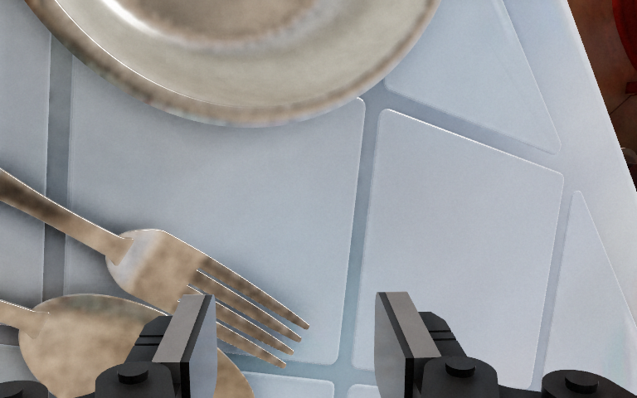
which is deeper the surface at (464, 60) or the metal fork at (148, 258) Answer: the surface at (464, 60)
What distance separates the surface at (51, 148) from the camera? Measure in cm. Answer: 20.7 cm
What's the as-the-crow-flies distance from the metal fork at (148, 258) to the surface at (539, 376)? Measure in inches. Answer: 8.1 in
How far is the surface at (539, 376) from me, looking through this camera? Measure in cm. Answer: 33.2 cm
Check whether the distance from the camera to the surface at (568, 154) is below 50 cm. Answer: yep
